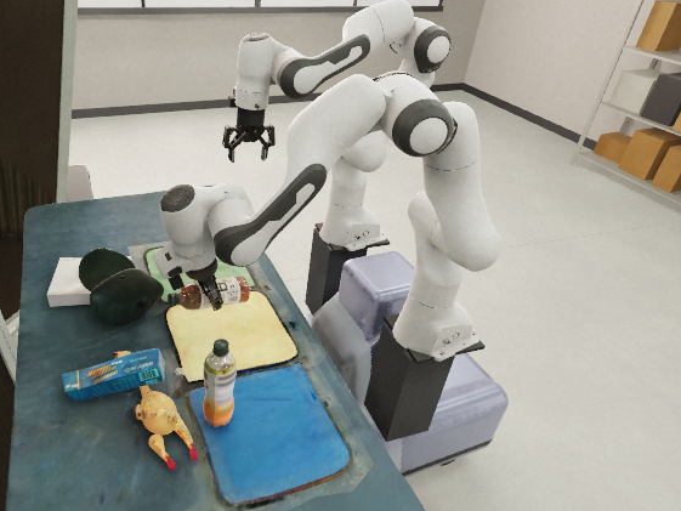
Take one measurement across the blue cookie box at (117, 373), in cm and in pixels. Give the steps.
True span ~ 21.4 cm
Edge pixels: (64, 386), (164, 362)
Apparent span = sqrt((164 - 64)**2 + (386 - 362)**2) = 103 px
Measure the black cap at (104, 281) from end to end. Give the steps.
True span ~ 21.9 cm
Edge pixels: (80, 263), (145, 313)
Apparent span = sqrt((145 - 80)**2 + (313 - 263)**2) = 82 px
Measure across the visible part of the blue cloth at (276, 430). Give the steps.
True span ~ 28.2 cm
Edge pixels: (205, 453), (331, 414)
Apparent span = sqrt((331 - 205)**2 + (453 - 414)**2) = 132 px
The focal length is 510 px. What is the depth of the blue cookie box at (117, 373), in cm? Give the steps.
Distance from the camera = focal length * true span / apparent span = 510 * 21.4 / 103 = 106.0 cm
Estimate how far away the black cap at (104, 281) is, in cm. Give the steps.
Distance from the camera = focal length * true span / apparent span = 510 * 21.9 / 82 = 136.2 cm
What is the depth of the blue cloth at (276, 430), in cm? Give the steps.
Distance from the camera = focal length * true span / apparent span = 510 * 28.2 / 132 = 109.0 cm
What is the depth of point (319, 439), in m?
1.062
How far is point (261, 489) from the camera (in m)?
0.965
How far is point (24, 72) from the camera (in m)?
1.625
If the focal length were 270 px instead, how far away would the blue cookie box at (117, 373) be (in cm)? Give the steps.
Distance from the camera = focal length * true span / apparent span = 270 * 21.4 / 103 = 56.1 cm
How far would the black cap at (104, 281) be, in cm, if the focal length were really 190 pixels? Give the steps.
Distance from the camera = focal length * true span / apparent span = 190 * 21.9 / 82 = 50.7 cm
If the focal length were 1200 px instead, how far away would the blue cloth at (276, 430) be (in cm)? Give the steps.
Distance from the camera = focal length * true span / apparent span = 1200 * 28.2 / 132 = 256.4 cm
